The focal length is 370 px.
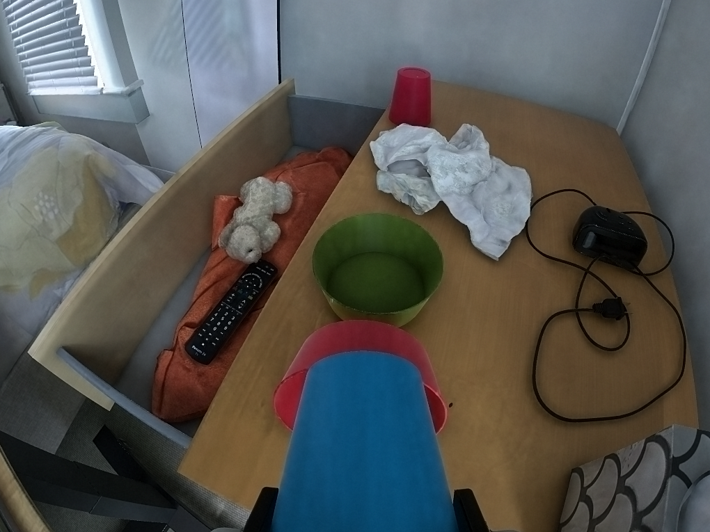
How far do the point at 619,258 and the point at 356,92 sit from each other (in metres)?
0.77

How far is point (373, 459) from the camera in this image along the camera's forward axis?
10.9 centimetres

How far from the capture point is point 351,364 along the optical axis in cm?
14.3

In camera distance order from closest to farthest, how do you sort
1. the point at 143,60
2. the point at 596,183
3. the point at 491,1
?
the point at 596,183 → the point at 491,1 → the point at 143,60

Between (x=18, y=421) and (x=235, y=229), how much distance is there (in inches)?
32.68

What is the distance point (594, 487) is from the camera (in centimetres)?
19.4

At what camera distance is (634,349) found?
12.13 inches

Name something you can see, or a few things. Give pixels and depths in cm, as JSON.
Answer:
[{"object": "red cup", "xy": [401, 110], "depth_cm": 55.3}, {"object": "white plush toy", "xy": [253, 221], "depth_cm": 62.4}, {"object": "black alarm clock", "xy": [614, 225], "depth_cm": 36.4}, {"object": "blue cup", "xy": [338, 491], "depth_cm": 10.1}, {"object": "green bowl", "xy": [365, 285], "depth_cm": 36.9}, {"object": "white crumpled sheets", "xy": [487, 197], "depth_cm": 43.7}]

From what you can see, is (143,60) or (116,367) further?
(143,60)

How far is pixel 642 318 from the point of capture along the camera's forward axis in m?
0.33

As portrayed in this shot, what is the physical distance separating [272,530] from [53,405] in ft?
3.54

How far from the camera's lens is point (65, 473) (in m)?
0.42

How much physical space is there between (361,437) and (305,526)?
0.04 meters

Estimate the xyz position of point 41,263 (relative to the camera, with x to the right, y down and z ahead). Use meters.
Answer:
(-0.784, 0.009, 0.683)

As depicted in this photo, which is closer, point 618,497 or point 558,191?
point 618,497

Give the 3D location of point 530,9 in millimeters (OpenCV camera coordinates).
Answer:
(365, -535, 572)

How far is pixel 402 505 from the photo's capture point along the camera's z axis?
0.10 metres

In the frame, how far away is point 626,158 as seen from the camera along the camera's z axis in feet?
1.78
